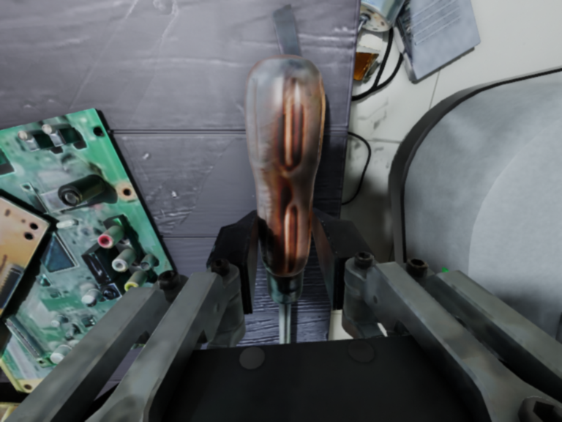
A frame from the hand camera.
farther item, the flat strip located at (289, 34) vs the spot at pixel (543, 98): the spot at pixel (543, 98)
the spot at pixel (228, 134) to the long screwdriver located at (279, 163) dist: 5 centimeters
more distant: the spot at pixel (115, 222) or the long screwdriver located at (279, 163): the spot at pixel (115, 222)
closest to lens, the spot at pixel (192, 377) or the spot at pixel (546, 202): the spot at pixel (192, 377)
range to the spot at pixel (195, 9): 12 centimeters
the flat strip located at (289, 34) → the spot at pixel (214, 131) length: 6 centimeters
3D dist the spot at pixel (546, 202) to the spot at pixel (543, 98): 11 centimeters
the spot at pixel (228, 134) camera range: 14 centimeters
